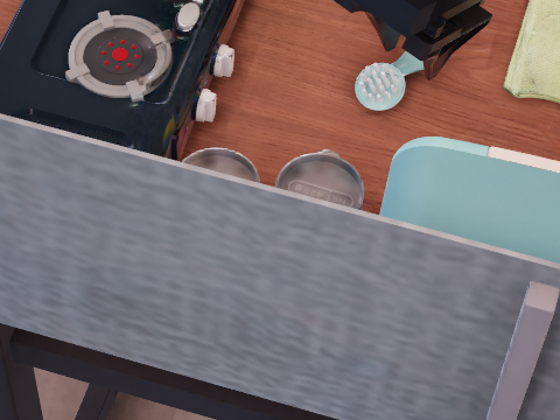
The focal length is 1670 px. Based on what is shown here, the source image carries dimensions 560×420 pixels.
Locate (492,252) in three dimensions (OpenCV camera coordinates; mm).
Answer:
(136, 27, 1062)

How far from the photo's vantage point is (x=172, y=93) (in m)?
1.312

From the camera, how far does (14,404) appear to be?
5.133ft

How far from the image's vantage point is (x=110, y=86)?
4.303 feet

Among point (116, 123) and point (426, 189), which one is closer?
point (426, 189)

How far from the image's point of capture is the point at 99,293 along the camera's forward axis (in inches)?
49.81

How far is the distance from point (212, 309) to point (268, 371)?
0.086 metres

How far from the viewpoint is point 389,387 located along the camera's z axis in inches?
49.37

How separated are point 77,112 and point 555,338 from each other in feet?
1.370

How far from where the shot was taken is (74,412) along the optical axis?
199.7 centimetres

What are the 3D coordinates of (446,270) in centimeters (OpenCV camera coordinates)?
(10.9, 3.9, 109.5)

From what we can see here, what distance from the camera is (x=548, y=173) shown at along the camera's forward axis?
45.39 inches

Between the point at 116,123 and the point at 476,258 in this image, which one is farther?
the point at 116,123

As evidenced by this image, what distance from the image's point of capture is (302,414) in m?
1.457

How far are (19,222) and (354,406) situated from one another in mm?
298

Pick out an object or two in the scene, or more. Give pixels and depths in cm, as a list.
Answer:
- turquoise scrub brush [369,88]: 136.2 cm

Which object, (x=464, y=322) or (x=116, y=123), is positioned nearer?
(x=464, y=322)

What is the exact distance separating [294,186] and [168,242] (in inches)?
4.57
